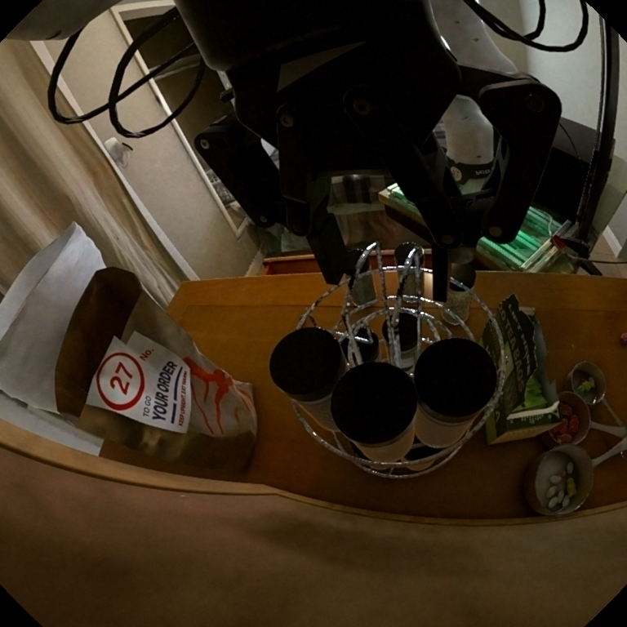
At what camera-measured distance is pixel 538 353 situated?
0.270 metres

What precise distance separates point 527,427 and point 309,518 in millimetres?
222

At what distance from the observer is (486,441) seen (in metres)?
0.282

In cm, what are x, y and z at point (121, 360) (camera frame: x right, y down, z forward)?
(-14.1, 3.4, 17.5)

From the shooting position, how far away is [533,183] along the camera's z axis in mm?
62

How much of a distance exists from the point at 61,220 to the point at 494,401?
3.794ft

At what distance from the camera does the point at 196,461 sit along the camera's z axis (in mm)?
240

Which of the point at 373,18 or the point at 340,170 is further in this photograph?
the point at 340,170

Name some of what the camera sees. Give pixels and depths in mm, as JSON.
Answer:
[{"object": "round container", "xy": [539, 486], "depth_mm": 219}, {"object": "silver spice rack", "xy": [359, 265], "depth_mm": 154}, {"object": "paper bag", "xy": [166, 394], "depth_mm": 208}]

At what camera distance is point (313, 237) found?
136 mm

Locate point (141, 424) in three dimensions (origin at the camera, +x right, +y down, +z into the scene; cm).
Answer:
(-13.5, 8.8, 18.4)

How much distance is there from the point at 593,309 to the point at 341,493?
0.485 metres

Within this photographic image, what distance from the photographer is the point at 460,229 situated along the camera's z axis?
0.093 m

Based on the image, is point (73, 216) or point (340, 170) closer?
point (340, 170)

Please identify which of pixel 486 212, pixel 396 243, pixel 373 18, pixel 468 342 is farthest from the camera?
pixel 396 243

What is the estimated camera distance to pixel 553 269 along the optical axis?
0.488 meters

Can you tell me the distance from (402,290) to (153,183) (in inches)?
57.91

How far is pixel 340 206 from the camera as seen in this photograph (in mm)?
1589
